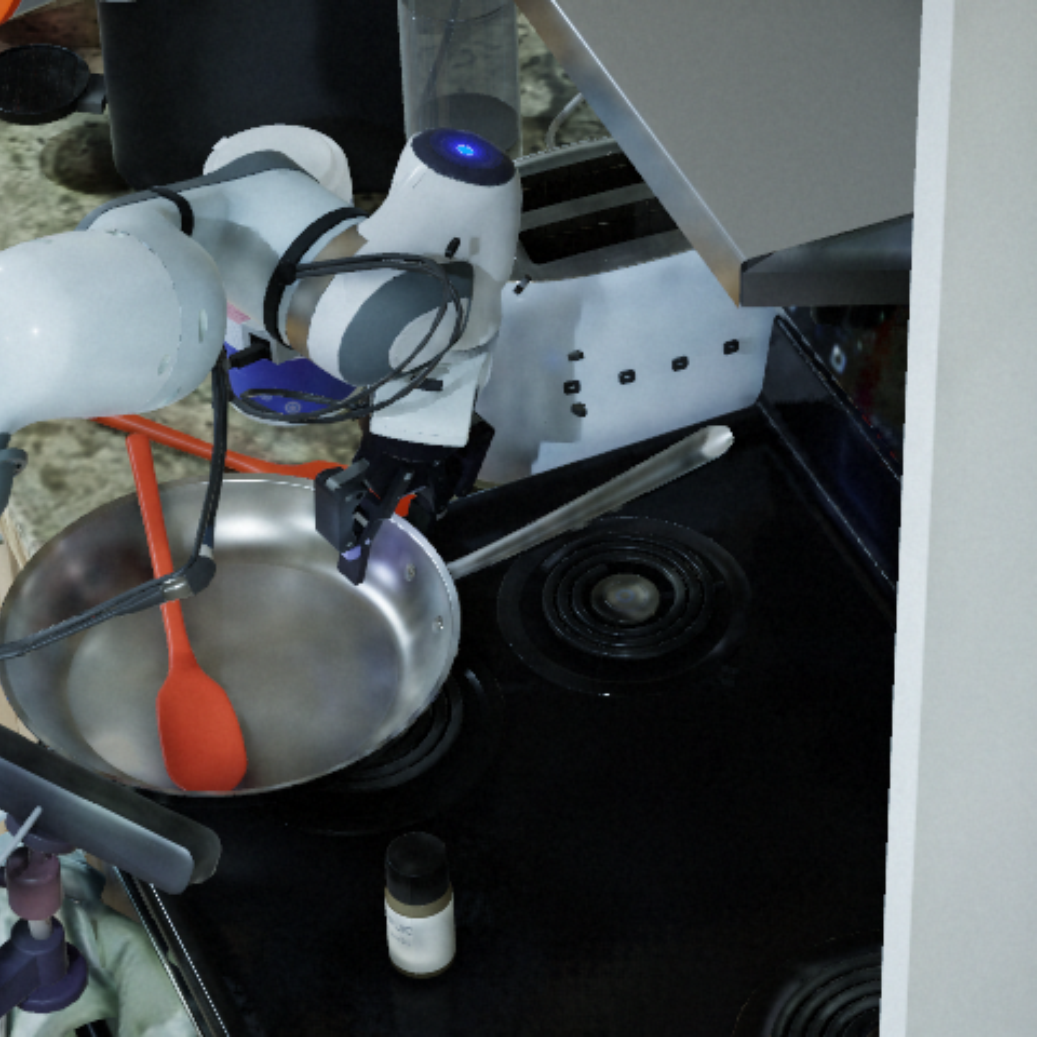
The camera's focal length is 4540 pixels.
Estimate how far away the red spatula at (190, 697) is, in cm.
306.9
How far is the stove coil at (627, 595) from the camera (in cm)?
309.7
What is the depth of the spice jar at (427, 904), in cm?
284.6
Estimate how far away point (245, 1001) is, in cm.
286.2
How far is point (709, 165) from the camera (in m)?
2.208
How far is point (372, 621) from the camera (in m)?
3.097
